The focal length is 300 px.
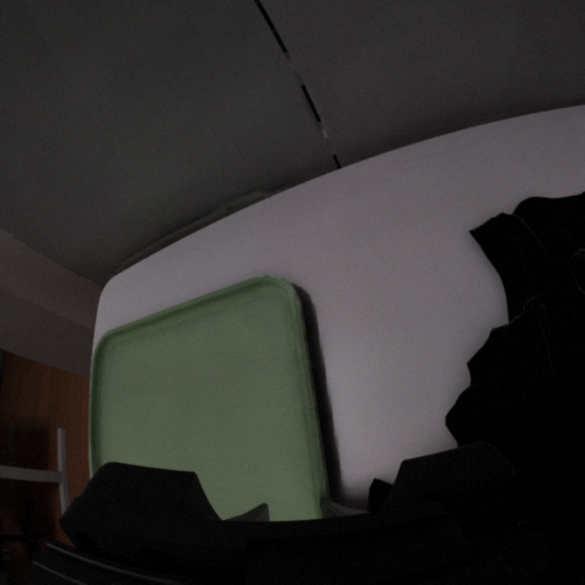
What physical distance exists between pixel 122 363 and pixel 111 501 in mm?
299

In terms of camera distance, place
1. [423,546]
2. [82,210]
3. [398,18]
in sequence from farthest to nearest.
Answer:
[82,210]
[398,18]
[423,546]

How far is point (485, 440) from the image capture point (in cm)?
13.9

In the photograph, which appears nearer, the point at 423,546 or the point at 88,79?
the point at 423,546

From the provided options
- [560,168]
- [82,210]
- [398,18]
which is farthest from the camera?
[82,210]

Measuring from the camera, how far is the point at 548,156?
185mm

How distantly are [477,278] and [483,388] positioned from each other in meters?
0.080

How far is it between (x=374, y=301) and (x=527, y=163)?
19.5 cm

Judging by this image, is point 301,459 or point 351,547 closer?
point 351,547

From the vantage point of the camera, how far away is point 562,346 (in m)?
0.122

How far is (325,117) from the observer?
0.782 feet

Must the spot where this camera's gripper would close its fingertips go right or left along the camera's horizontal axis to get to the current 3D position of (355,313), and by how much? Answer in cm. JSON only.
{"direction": "right", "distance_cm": 4.3}

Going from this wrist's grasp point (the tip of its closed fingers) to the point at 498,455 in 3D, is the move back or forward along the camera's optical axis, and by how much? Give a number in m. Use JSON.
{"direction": "back", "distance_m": 0.087}

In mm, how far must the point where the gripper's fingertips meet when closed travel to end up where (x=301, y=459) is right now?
53

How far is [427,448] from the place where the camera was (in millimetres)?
155

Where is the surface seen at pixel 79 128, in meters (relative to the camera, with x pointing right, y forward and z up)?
(-0.197, 0.201, 0.152)

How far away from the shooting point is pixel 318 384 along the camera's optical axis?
20.0 centimetres

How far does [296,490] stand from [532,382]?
0.525ft

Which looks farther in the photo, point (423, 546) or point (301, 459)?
point (301, 459)

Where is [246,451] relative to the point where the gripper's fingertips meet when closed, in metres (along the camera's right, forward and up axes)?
(-0.035, 0.069, -0.004)

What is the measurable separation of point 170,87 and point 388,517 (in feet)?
0.917

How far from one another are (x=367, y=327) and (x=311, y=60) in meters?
0.211

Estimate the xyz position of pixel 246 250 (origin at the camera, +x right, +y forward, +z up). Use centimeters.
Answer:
(-4.3, 27.6, 3.9)

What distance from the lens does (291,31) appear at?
16.5cm

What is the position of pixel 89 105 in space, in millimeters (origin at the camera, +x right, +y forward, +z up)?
(-178, 185, 163)

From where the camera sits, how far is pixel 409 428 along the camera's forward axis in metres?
0.164

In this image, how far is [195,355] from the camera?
0.816 feet
